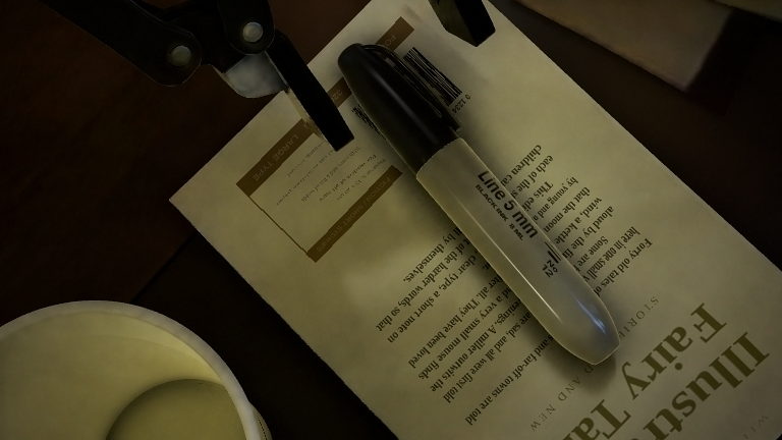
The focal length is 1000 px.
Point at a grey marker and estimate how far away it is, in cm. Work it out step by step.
Location: (550, 301)
Opposite edges: (435, 153), (609, 356)
Size in pixels = √((609 - 435)² + (356 - 153)²) = 267 px
Actual size ≈ 8.4 cm
Distance = focal length × actual size / size in pixels = 1000 × 8.4 / 267 = 31.5 cm
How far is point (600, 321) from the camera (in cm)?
31.3
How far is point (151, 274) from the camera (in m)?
0.365
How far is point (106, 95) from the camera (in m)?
0.389
